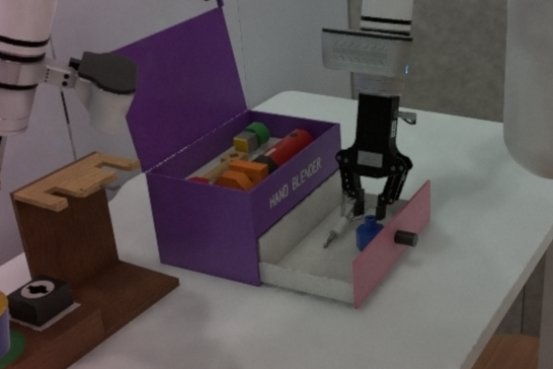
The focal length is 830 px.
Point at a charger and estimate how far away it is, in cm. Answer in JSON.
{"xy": [25, 305], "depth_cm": 81.6}
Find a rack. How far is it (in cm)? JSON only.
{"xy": [55, 219], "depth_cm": 89.5}
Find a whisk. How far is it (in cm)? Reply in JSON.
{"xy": [340, 223], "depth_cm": 103.0}
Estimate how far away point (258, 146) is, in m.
1.078
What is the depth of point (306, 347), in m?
0.851
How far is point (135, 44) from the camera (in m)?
0.932
